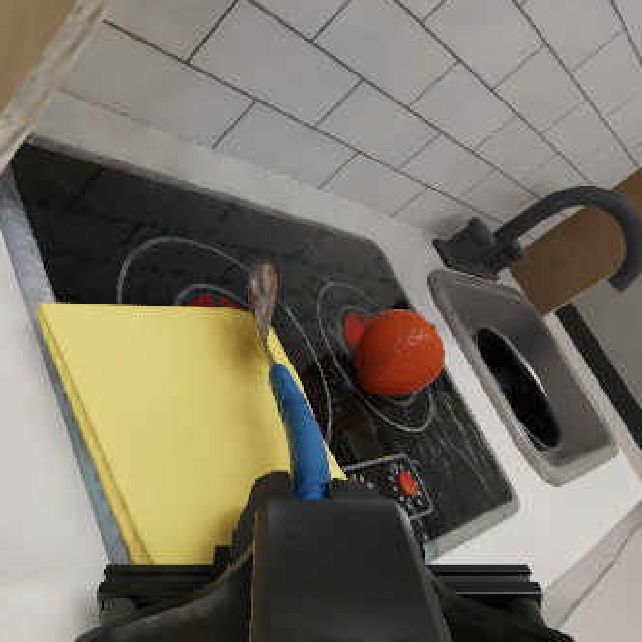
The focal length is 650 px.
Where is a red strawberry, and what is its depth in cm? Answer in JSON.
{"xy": [399, 341], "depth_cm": 29.2}
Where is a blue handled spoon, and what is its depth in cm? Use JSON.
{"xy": [316, 466], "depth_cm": 18.3}
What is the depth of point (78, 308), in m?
0.196
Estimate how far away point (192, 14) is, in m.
0.262
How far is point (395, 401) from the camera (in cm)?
32.8
